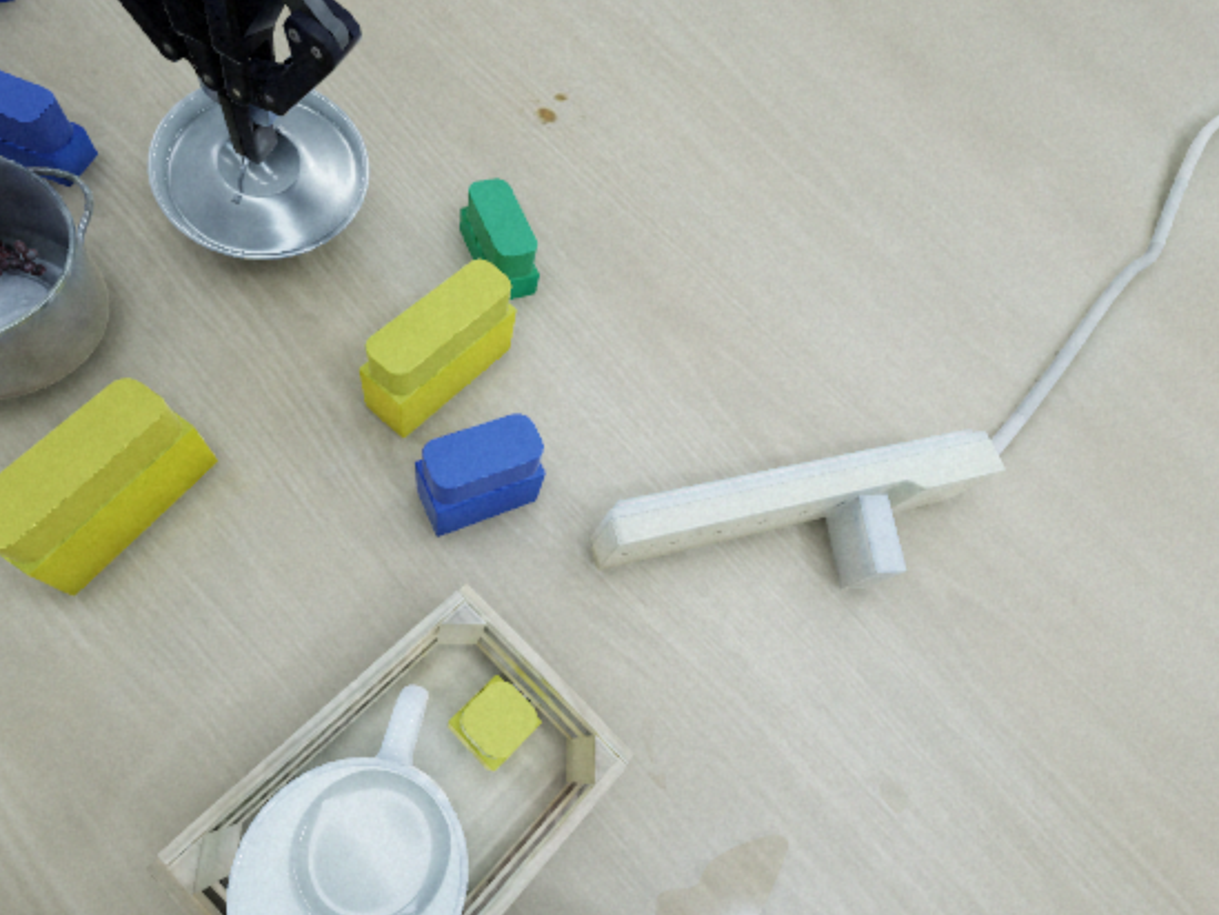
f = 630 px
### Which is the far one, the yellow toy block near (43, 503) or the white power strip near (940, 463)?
the white power strip

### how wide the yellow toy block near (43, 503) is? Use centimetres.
roughly 6.4 cm

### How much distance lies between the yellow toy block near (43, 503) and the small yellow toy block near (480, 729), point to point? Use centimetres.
roughly 20.8 cm

